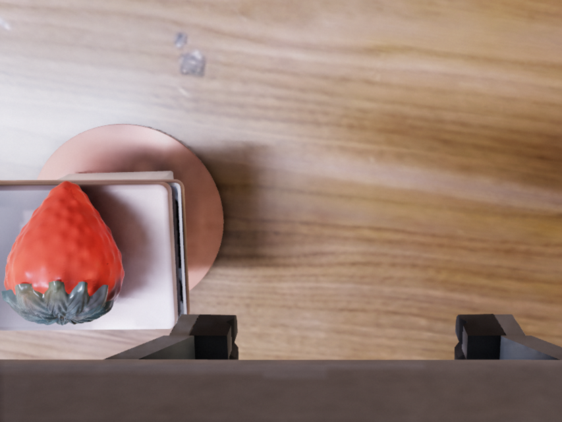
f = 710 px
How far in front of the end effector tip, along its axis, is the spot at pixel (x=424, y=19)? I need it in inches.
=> The spot at pixel (x=424, y=19) lies ahead of the gripper tips, along the gripper axis, by 7.3 inches.
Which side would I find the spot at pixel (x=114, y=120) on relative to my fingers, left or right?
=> To line up with the spot at pixel (x=114, y=120), the gripper must shift left.
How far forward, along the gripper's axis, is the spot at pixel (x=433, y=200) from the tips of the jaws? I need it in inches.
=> Only counting the approach direction, the spot at pixel (x=433, y=200) is forward of the fingertip plane by 7.2 inches.
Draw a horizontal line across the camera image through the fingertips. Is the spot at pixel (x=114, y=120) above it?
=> Yes.
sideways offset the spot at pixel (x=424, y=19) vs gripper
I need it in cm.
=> The arm's lateral step to align the jaws with the spot at pixel (x=424, y=19) is 4.1 centimeters to the right.
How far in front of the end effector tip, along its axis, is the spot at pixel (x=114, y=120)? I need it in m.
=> The axial distance from the jaws to the spot at pixel (x=114, y=120) is 0.180 meters.
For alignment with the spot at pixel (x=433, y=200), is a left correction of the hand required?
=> No
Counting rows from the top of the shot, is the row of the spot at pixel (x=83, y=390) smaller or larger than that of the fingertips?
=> The row number is larger for the spot at pixel (x=83, y=390).
